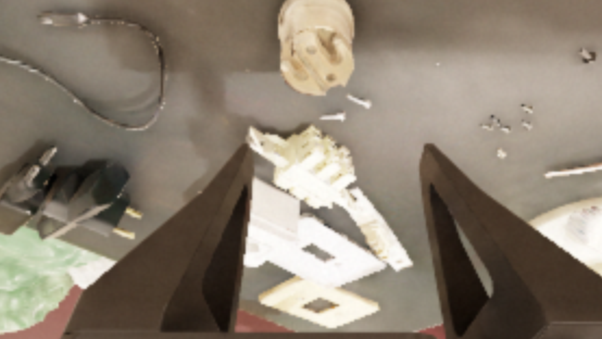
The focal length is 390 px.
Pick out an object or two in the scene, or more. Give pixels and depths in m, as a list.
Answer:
- cream switch module [324, 170]: 0.256 m
- beige lamp socket [331, 27]: 0.170 m

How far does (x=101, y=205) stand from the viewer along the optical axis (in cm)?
28.0

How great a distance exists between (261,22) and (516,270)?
174mm

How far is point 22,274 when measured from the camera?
50.2cm

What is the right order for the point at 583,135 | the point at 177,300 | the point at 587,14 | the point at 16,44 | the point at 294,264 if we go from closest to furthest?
the point at 177,300
the point at 587,14
the point at 16,44
the point at 583,135
the point at 294,264

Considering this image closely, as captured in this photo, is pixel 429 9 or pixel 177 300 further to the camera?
pixel 429 9

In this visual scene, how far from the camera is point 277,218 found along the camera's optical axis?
11.88 inches

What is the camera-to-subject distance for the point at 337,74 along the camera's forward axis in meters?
0.178

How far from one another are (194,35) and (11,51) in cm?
10.9

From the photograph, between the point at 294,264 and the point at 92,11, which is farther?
the point at 294,264

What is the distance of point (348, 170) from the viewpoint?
269 mm

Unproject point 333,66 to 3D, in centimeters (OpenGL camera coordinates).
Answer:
(1.6, 4.9, -17.5)

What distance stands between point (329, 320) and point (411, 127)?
33.0 cm

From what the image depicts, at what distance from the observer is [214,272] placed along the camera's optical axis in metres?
0.133

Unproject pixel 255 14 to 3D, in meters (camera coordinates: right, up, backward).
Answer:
(-0.024, 0.086, -0.203)

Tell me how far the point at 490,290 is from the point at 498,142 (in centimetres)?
25.2

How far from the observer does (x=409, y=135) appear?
0.887 feet

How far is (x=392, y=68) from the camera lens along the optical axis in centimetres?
22.7
